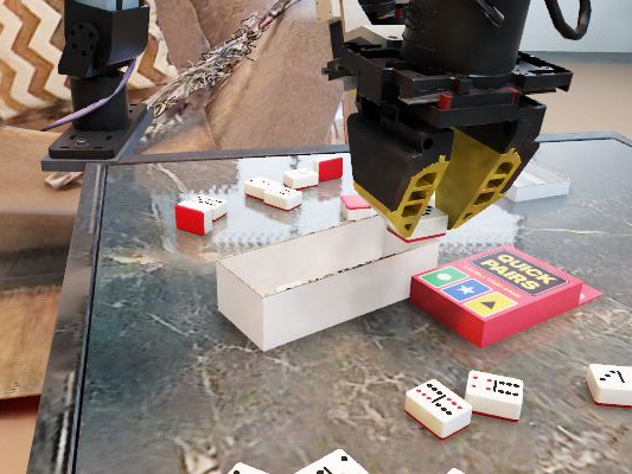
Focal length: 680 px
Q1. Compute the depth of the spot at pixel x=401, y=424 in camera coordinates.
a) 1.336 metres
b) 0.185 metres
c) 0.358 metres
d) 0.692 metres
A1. c

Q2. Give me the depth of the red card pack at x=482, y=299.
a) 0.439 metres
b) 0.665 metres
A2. a

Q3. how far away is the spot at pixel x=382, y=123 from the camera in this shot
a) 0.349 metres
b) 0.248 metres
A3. a

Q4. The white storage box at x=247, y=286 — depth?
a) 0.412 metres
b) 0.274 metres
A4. a

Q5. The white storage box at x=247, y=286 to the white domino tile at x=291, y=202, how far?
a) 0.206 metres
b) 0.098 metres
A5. a

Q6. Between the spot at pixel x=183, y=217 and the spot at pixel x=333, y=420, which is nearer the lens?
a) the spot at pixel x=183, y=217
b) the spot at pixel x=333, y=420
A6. b

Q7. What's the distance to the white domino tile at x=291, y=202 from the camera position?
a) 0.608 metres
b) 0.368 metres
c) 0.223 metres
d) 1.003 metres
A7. a

